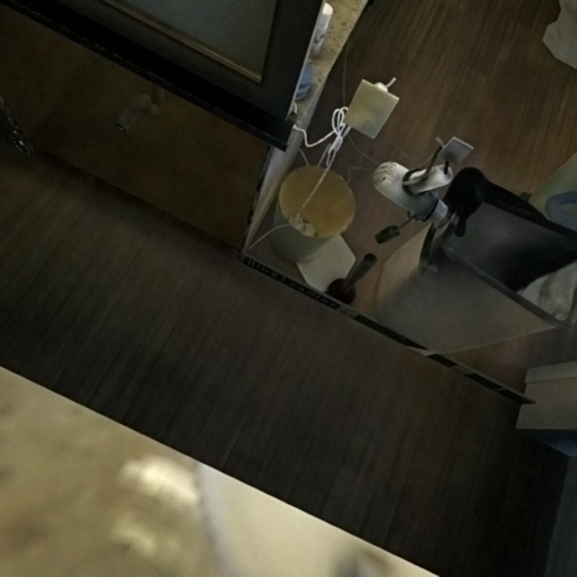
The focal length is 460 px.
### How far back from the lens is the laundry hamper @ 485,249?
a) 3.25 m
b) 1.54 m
b) 1.54 m

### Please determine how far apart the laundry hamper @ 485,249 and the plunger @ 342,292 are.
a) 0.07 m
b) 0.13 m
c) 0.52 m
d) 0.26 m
c) 0.52 m

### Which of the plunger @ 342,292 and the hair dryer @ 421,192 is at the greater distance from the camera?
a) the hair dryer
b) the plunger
b) the plunger

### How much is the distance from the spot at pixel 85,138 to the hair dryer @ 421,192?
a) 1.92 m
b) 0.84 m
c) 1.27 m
c) 1.27 m

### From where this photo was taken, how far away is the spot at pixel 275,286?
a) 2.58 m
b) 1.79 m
b) 1.79 m

